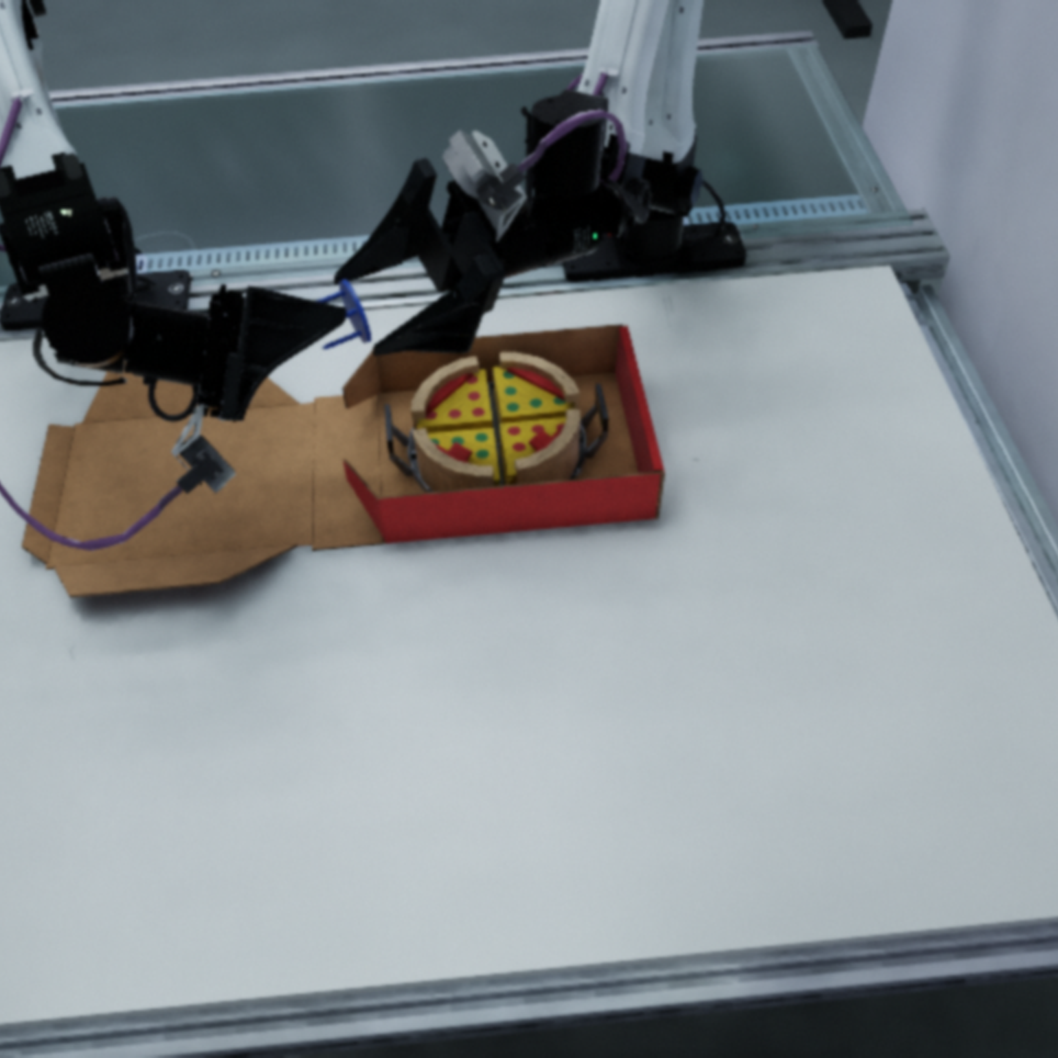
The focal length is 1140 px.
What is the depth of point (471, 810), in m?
0.85
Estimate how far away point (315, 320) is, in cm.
87.9
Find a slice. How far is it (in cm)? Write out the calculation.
Position in the image: (436, 403)
Edges: (411, 402), (488, 391)
Apparent size = sqrt((488 - 411)**2 + (402 - 391)**2) = 78 px
True size ~ 7.6 cm
Depth = focal length * true size / apparent size = 1140 * 7.6 / 78 = 111.1 cm
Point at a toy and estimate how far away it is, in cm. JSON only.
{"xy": [559, 465], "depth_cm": 102.0}
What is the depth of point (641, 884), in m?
0.81
